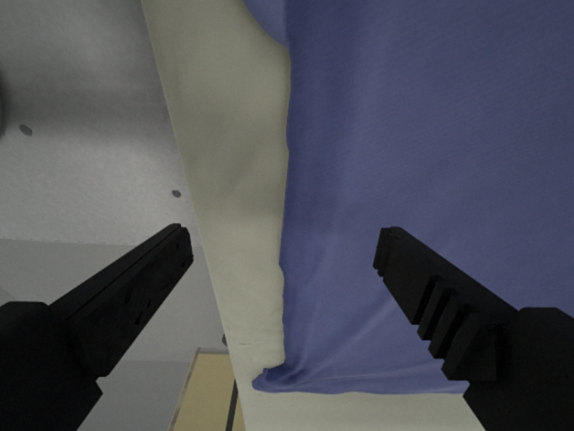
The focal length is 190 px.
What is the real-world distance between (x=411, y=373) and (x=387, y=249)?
0.760 ft

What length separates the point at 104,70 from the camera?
18.7cm

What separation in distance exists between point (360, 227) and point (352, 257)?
0.019 metres

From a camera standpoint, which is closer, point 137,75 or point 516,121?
point 516,121

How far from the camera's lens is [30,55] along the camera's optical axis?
181mm

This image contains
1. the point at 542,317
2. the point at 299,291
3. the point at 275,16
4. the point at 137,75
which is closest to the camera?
the point at 542,317

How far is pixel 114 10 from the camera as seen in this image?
163mm

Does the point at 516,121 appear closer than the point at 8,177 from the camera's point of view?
Yes

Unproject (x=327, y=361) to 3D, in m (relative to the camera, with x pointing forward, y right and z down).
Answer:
(0.174, 0.038, 0.135)

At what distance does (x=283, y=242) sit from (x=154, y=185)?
247 millimetres

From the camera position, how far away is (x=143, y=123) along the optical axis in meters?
0.214

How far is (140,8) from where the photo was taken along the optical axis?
0.162 metres

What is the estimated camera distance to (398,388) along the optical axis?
22.5 centimetres

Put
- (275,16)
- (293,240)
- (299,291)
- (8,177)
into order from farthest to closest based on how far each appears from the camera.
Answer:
1. (8,177)
2. (299,291)
3. (293,240)
4. (275,16)

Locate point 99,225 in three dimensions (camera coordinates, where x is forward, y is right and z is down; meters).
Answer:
(0.300, -0.297, 0.016)

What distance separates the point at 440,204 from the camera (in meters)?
0.078

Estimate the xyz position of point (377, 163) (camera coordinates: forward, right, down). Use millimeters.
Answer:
(69, 33, -19)

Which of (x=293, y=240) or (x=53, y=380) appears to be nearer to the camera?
(x=53, y=380)

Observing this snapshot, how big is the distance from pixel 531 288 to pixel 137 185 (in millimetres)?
387

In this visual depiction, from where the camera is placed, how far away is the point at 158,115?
0.209m

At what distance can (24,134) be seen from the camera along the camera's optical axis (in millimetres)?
222

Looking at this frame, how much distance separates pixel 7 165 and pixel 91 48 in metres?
0.210

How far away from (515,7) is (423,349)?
0.207 meters
